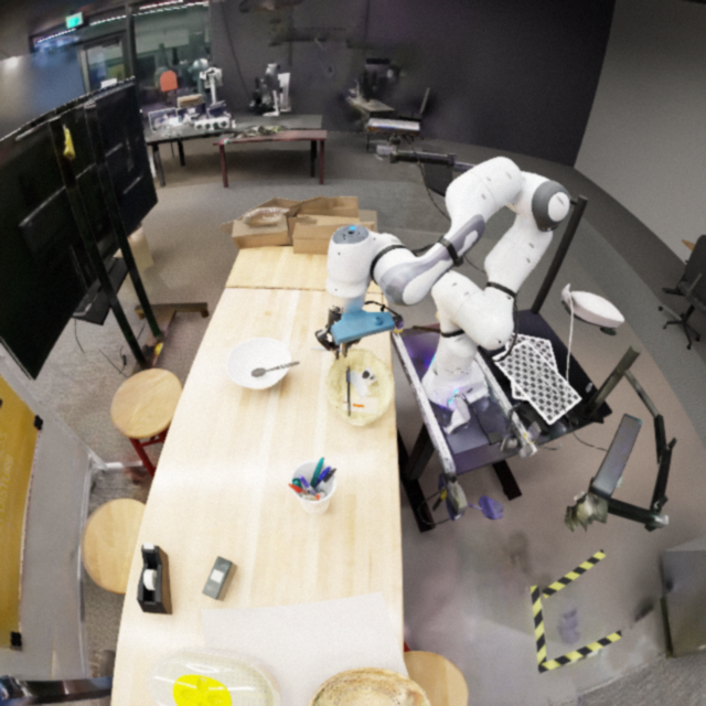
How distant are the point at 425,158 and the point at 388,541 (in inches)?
44.33

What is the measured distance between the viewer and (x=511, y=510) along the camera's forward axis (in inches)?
65.10

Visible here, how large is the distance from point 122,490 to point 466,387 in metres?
1.77

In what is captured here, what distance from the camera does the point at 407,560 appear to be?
1480 millimetres

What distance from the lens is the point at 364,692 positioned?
47.8 cm

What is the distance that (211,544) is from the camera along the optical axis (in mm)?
672

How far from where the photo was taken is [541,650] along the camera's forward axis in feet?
3.70

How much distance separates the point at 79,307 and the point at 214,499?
5.027ft

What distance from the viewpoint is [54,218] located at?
3.759 ft

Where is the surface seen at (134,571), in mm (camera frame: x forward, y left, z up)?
(597, 484, -484)

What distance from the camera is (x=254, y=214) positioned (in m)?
1.38

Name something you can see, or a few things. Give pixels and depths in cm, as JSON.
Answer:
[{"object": "pale yellow basket", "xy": [362, 357], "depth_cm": 100.8}, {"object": "white bowl", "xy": [275, 352], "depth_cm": 99.6}, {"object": "black tape dispenser", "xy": [156, 599], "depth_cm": 52.3}]

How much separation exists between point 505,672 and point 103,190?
9.936 ft

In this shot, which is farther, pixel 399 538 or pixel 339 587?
pixel 399 538

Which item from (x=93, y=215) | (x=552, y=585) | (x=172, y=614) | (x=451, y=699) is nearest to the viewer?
(x=172, y=614)

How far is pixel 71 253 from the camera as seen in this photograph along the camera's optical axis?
1.34 metres

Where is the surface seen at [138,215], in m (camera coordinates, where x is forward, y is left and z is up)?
(1.974, 1.406, 0.900)

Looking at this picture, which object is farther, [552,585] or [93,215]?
[93,215]
